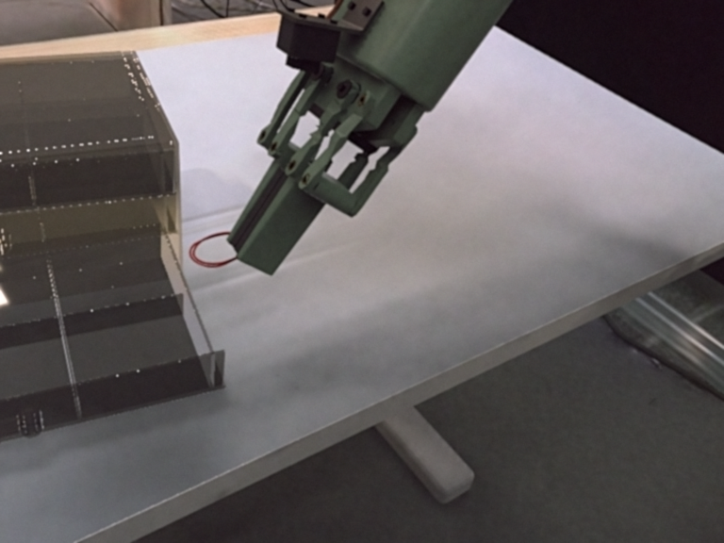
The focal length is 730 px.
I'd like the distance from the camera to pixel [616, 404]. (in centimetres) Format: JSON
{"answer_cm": 134}
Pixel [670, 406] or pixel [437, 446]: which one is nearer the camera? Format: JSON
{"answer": "pixel [437, 446]"}
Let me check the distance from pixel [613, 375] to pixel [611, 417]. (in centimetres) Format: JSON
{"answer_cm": 11}
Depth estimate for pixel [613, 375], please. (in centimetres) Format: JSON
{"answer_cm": 140}
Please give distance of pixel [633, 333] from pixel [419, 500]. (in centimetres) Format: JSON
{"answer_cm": 64}
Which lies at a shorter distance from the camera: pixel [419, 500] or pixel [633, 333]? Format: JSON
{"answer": "pixel [419, 500]"}
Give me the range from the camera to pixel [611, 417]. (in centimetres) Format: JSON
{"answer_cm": 131}
